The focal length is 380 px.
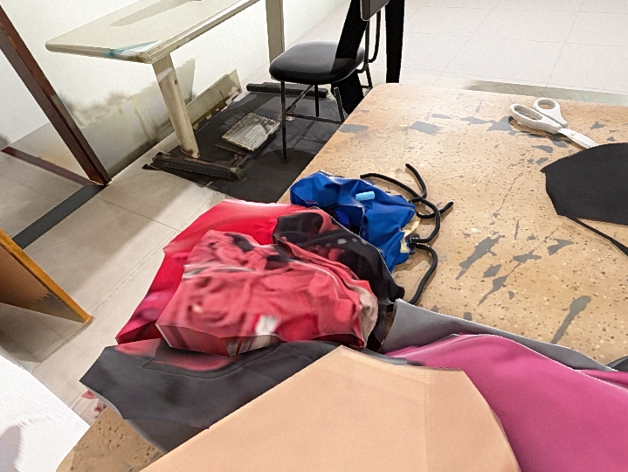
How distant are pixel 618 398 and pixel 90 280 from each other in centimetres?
180.3

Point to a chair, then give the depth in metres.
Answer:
(290, 65), 1.747 metres

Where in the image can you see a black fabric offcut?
(624, 249)

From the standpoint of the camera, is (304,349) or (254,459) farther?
(304,349)

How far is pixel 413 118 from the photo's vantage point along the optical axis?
2.359ft

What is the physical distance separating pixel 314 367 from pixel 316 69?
1631 millimetres

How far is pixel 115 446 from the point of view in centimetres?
37.2

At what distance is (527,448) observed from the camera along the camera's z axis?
0.229 m

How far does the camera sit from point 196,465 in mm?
236

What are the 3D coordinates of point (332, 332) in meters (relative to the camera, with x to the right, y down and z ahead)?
(0.016, 0.084, 0.330)

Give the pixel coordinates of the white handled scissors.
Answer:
(543,119)

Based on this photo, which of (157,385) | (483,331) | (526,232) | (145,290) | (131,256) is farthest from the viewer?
(131,256)

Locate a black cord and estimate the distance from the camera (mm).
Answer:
(433, 265), 469 mm

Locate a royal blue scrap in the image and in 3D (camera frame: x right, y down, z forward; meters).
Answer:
(390, 219), at (0.103, -0.022, 0.507)

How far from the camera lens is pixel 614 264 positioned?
447 millimetres

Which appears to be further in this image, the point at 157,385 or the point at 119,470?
the point at 119,470

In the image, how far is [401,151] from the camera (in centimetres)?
65.1

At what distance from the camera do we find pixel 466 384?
25.1 cm

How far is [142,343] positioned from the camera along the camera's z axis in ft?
1.080

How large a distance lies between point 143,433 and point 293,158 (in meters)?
1.867

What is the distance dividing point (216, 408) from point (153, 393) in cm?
4.5

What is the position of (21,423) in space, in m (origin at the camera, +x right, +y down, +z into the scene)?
(-0.468, 0.300, 0.596)
